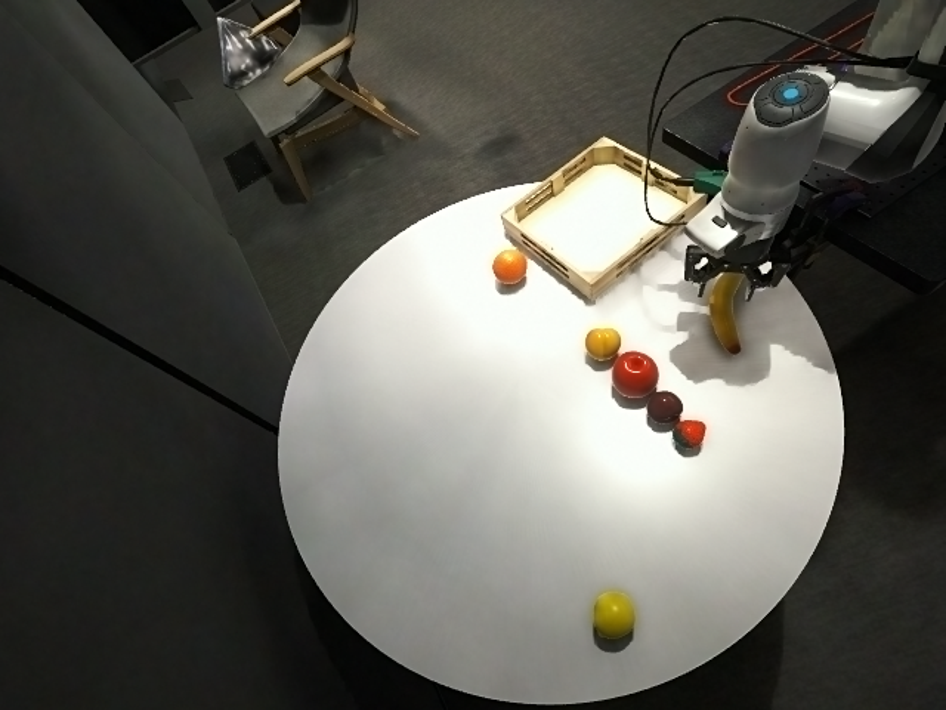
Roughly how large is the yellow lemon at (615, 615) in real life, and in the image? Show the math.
True size ≈ 5.3 cm
Opposite edges: (593, 615), (635, 615)
Size in pixels = 635 - 593 = 42 px
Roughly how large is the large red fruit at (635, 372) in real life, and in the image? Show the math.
True size ≈ 7.6 cm
Opposite edges: (635, 350), (635, 397)
Size in pixels = 397 - 350 = 47 px
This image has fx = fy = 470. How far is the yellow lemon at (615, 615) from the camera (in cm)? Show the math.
Depth = focal length * true size / size in pixels = 470 * 5.3 / 42 = 59.3 cm
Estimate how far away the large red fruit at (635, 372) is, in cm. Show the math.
Depth = focal length * true size / size in pixels = 470 * 7.6 / 47 = 76.0 cm
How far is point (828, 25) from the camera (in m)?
1.11
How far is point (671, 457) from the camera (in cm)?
73.1
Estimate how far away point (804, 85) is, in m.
0.50
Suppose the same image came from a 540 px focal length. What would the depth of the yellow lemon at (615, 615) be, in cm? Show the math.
Depth = focal length * true size / size in pixels = 540 * 5.3 / 42 = 68.1 cm
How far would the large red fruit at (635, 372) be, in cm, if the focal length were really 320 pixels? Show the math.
Depth = focal length * true size / size in pixels = 320 * 7.6 / 47 = 51.7 cm
